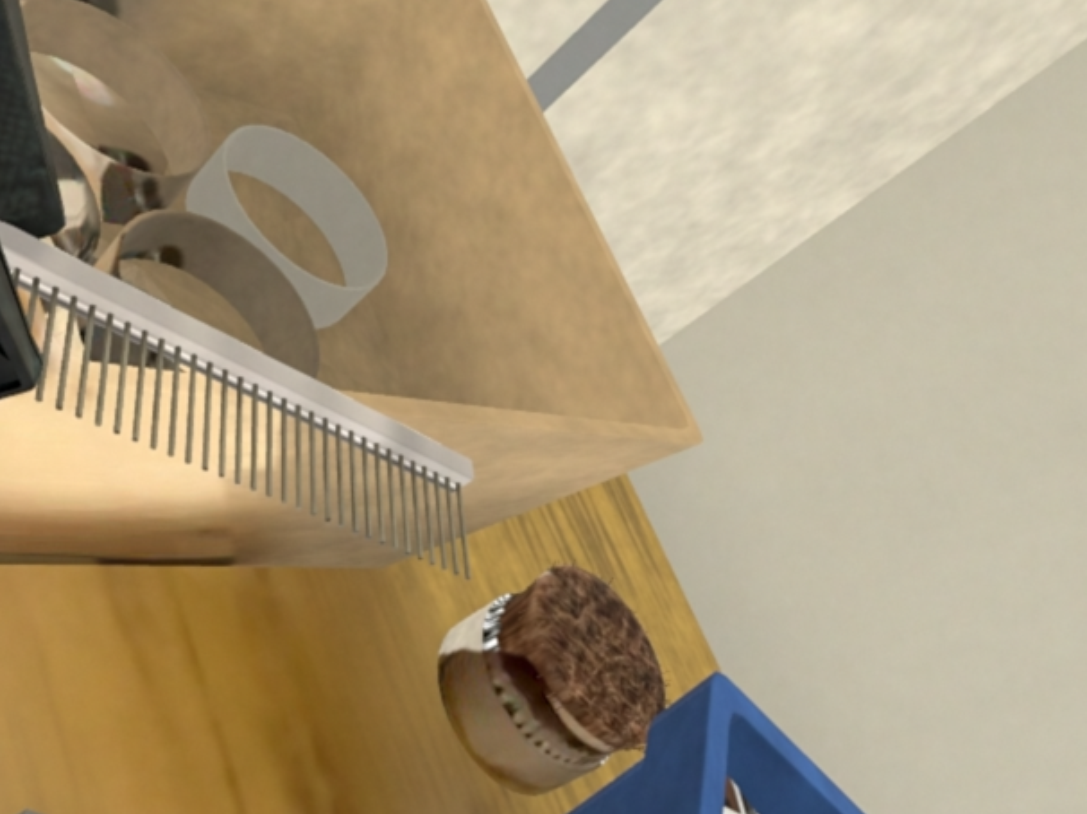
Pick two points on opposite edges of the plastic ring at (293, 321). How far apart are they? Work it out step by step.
Actual size ≈ 7.8 cm
Edges: (124, 228), (313, 325)
Apparent size = √((313 - 124)² + (325 - 228)²) = 212 px
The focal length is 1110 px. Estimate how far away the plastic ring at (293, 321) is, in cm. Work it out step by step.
Depth = focal length · actual size / apparent size = 1110 · 7.8 / 212 = 40.8 cm
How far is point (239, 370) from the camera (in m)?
0.190
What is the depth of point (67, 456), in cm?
27.3
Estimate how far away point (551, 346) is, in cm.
45.1
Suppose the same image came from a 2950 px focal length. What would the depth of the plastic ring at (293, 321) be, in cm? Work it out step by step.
Depth = focal length · actual size / apparent size = 2950 · 7.8 / 212 = 108.5 cm
